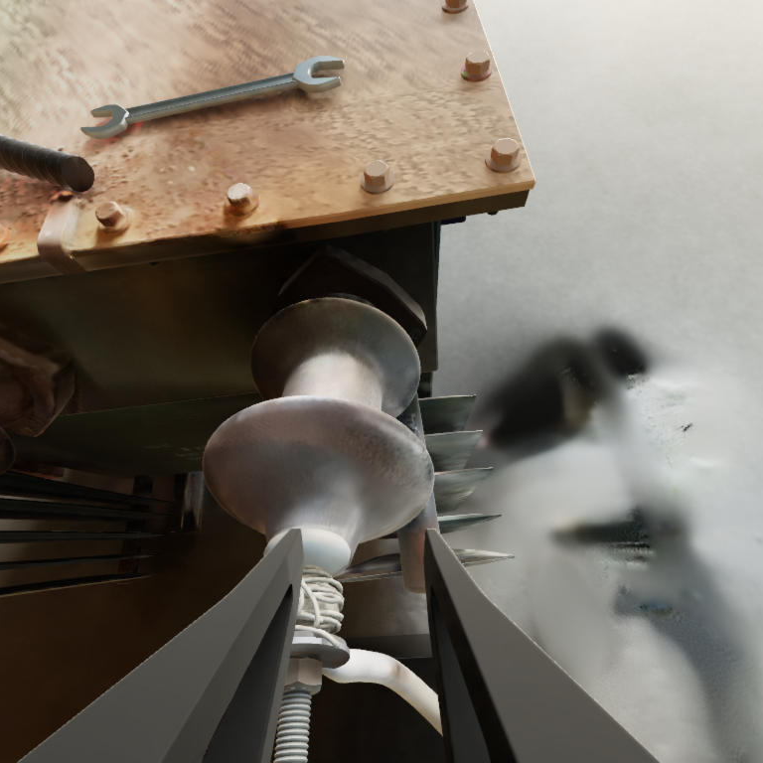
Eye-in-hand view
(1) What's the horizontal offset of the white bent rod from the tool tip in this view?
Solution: Right by 0.007 m
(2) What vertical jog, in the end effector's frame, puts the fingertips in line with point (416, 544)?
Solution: Down by 0.241 m
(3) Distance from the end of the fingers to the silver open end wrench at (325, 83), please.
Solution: 0.333 m
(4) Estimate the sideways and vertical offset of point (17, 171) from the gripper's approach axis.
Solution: Left by 0.265 m, up by 0.124 m
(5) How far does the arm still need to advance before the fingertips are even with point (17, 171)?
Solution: 0.233 m
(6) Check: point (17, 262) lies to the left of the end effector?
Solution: Yep
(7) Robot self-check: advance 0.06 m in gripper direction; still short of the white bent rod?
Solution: Nope
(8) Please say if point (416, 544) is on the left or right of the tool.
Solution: Right
